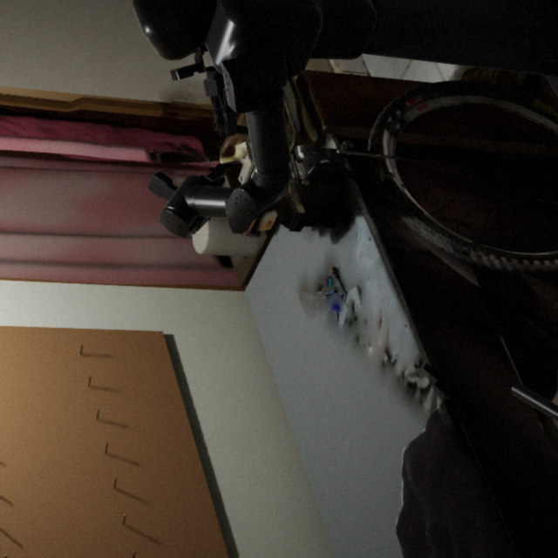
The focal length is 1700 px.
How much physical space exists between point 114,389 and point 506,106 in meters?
1.278

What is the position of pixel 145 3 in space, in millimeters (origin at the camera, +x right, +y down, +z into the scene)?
(-300, -618, 3804)

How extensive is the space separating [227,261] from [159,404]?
696 millimetres

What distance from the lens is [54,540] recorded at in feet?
12.951

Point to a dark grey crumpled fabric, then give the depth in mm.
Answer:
[430, 521], 3676 mm

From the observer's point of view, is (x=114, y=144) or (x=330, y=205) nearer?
(x=330, y=205)

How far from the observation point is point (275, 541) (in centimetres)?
420.5

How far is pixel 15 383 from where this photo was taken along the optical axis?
422.8 centimetres

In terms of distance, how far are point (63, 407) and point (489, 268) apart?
1.109m

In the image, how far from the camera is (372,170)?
4226 mm

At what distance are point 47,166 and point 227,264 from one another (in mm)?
602

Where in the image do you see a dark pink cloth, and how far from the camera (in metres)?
(117, 138), 5.056 metres

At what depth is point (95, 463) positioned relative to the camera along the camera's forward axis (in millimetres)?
4147

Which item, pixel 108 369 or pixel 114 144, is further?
pixel 114 144

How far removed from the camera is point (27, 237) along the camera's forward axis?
466.9 cm

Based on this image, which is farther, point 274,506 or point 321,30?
point 274,506

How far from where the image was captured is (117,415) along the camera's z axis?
4.278 metres

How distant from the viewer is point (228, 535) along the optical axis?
416.3cm

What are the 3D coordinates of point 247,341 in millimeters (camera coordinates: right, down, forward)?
(-87, 171, 4650)
